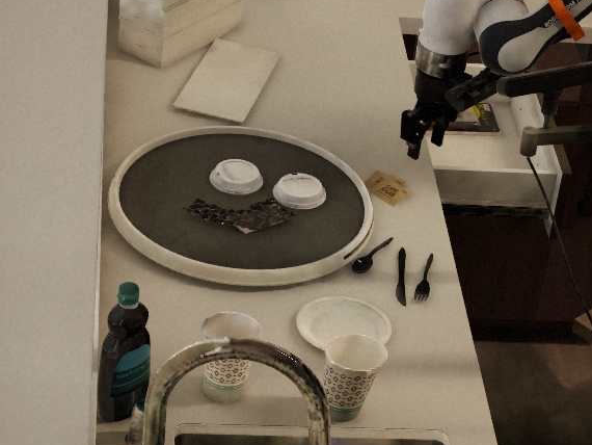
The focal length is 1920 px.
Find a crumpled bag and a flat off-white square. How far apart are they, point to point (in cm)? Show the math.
Crumpled bag: pixel (248, 217), depth ≈ 322.6 cm
Flat off-white square: pixel (221, 94), depth ≈ 359.3 cm
Gap in the image plane ≈ 24.1 cm
Depth gap = 359.3 - 322.6 = 36.7 cm
Total distance = sqrt(gap in the image plane^2 + depth gap^2) = sqrt(24.1^2 + 36.7^2) = 43.9 cm
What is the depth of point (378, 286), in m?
3.163
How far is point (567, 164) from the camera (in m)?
3.626
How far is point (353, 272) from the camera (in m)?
3.187
